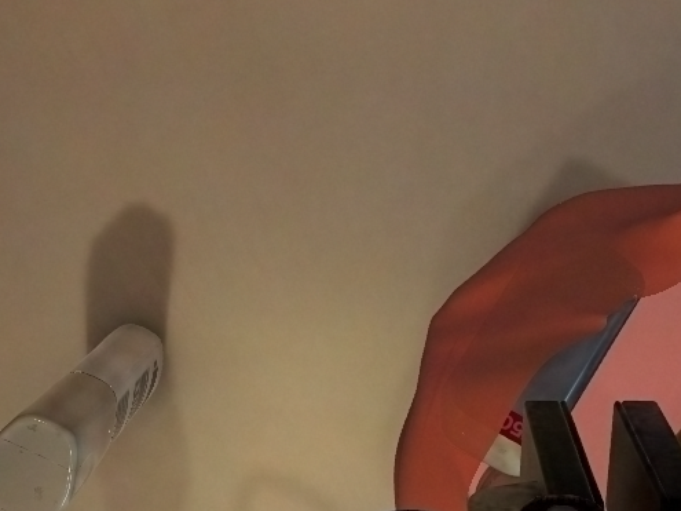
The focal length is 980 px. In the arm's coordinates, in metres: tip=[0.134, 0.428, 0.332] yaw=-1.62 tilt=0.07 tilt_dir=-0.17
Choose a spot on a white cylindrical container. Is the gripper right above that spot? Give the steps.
White cylindrical container: pixel (136, 354)
Spot straight below the gripper: (477, 229)
Offset right in the picture ≈ -0.135 m
Offset up in the picture ≈ -0.047 m
Picture right, in the arm's axes = (cos(yaw), sin(yaw)) = (cos(-1.62), sin(-1.62)) = (-0.049, -0.999)
Picture up, in the arm's axes = (-sin(yaw), cos(yaw)) = (0.999, -0.049)
Move = offset right * picture right + offset up * picture up = -0.135 * (-0.049, -0.999) + (-0.047) * (0.999, -0.049) = (-0.040, 0.137) m
New position = tip + move = (0.134, 0.428) + (-0.040, 0.137) = (0.094, 0.565) m
Length of the move = sqrt((-0.040)^2 + 0.137^2) = 0.143 m
Lined up (within 0.02 m)? 0.143 >= 0.02, so no
